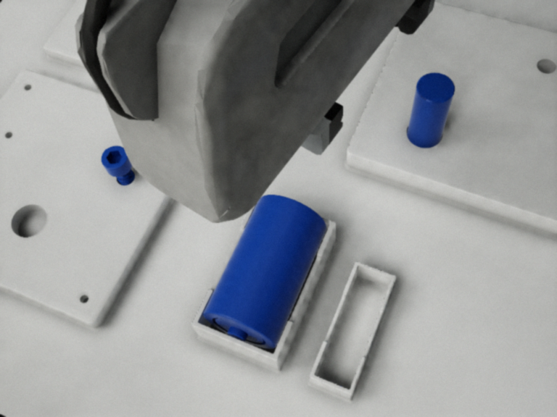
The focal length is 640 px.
**Question:** Depth to pixel (x=501, y=234), please. Tell me briefly.
**Answer:** 11.6 in, roughly.

**Question:** Hey, which is nearer the camera, the thick blue cylinder at pixel (x=275, y=263) or the small blue bolt at pixel (x=125, y=176)? Tell me briefly.
**Answer:** Should be the thick blue cylinder.

**Question:** Estimate how far from the lens the blue peg at pixel (x=426, y=129) is. Tell me briefly.
**Answer:** 11.4 in.

